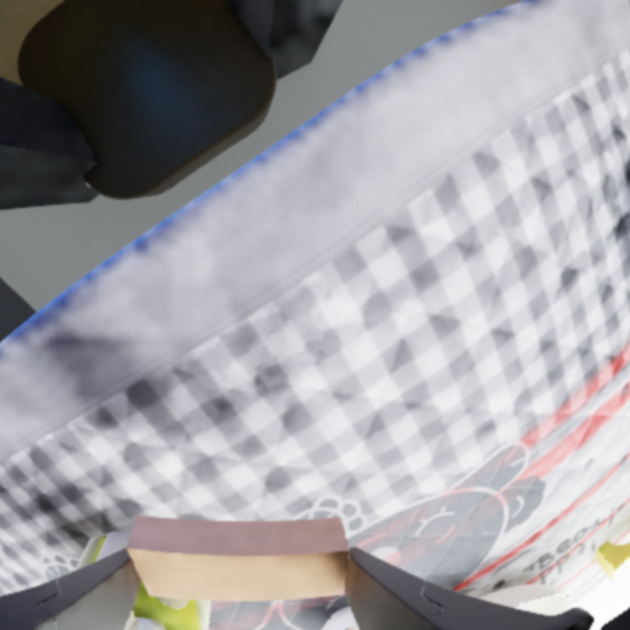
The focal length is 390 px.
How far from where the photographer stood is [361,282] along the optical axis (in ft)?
0.41

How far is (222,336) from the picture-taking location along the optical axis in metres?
0.12

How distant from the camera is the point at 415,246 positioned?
0.408 ft

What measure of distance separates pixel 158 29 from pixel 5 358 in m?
0.69

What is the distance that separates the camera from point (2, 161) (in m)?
0.32

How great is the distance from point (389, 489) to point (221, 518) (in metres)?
0.07

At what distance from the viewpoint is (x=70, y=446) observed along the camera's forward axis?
12.6 centimetres

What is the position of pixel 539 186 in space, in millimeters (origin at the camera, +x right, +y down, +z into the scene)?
(87, -46, 127)

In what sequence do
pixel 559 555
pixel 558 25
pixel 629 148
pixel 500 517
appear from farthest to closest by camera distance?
pixel 559 555
pixel 500 517
pixel 629 148
pixel 558 25

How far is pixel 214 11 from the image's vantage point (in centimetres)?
53.1

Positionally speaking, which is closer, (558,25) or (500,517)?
(558,25)

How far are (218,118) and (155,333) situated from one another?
23.76 inches

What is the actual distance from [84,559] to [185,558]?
0.08 meters

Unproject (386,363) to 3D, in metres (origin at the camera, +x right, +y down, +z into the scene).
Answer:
(0.025, 0.017, 0.136)

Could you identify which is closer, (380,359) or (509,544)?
(380,359)

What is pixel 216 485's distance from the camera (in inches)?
5.55

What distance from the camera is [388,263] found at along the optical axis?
125 millimetres
